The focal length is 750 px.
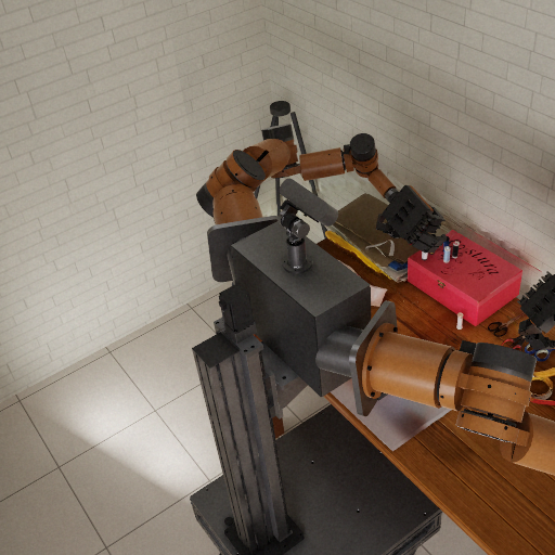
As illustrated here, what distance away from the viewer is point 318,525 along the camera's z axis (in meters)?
2.286

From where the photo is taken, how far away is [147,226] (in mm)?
3319

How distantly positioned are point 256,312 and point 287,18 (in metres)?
1.580

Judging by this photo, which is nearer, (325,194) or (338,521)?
(338,521)

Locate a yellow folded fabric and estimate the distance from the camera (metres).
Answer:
(349, 247), 2.669 metres

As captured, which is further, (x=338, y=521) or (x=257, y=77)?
(x=257, y=77)

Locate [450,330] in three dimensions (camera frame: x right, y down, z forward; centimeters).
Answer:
(54.7, 16.6, 235.6)

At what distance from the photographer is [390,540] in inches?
87.63

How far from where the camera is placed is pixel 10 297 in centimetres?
308.4

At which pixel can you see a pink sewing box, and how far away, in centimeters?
[485, 273], 238.0 centimeters

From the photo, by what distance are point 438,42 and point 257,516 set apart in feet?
5.055

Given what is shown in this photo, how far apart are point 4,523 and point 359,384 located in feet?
6.278

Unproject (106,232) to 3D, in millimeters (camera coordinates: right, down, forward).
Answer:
(-734, -193, 3205)

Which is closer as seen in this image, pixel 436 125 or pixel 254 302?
pixel 254 302

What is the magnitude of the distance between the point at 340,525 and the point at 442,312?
74.2cm

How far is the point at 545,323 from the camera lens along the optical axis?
6.131ft

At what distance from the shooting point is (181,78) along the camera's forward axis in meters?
3.041

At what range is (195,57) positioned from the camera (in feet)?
9.946

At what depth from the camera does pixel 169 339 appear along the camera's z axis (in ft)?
11.560
